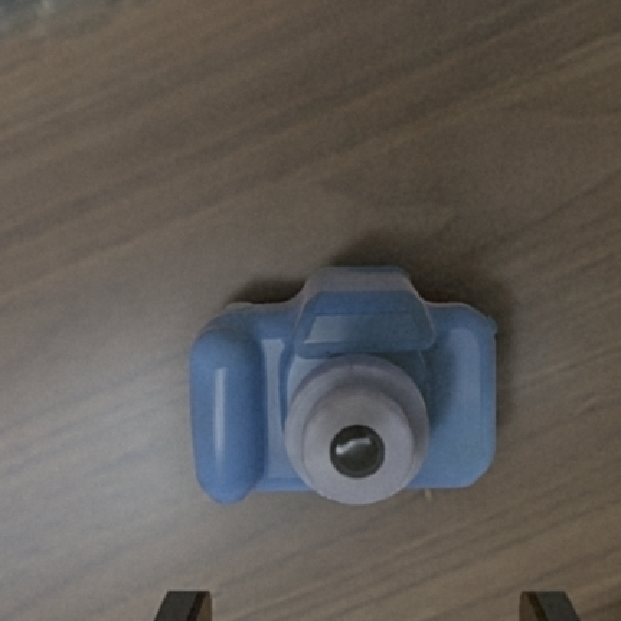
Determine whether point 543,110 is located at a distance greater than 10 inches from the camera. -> No
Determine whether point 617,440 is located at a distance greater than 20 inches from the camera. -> No
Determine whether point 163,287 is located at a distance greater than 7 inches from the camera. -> Yes
